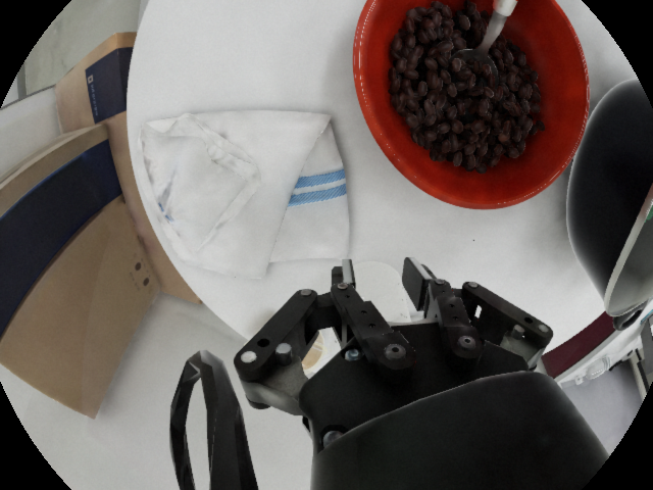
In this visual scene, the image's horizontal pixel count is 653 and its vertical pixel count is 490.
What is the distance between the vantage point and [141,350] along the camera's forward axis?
0.562m

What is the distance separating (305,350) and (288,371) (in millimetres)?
31

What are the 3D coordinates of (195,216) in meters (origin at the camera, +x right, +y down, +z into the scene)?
(-0.138, -0.029, 0.230)

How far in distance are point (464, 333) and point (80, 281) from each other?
0.662 m

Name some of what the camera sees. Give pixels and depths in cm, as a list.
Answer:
- white towel (233,183): 20.0 cm
- carton (64,218): 28.9 cm

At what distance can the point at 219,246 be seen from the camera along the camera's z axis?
0.256m

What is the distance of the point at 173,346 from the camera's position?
0.611 m

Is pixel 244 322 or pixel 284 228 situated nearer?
pixel 284 228

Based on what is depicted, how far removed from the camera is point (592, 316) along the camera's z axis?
0.293m

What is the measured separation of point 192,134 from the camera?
172 mm

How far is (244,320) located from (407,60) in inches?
15.01

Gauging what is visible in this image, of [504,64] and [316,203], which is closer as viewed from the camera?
[504,64]

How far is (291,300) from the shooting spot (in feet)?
0.363

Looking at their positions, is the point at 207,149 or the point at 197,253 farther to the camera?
the point at 197,253

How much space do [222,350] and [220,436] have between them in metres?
0.762

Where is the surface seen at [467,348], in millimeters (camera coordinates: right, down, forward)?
(45, 33, 63)

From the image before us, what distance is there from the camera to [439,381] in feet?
0.207

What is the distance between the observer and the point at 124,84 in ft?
0.995
